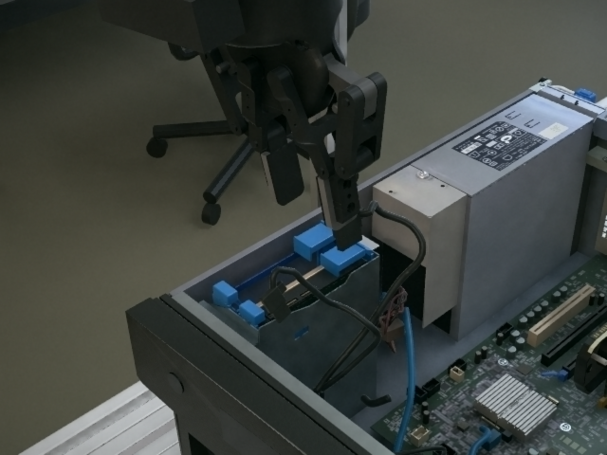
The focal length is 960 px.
**Estimate depth: the black wire at pixel [284, 271]. Measure in metres. Just the number.**
0.602

**The cable plug at pixel [274, 303] vs the point at [583, 267]: is the first one nearer the camera? (Y/N)**
Y

**Which is closest to the camera between the point at [248, 402] and the point at [69, 216]?**
point at [248, 402]

**depth of the point at [1, 310]
Measure in metres. Just the number.**
2.158

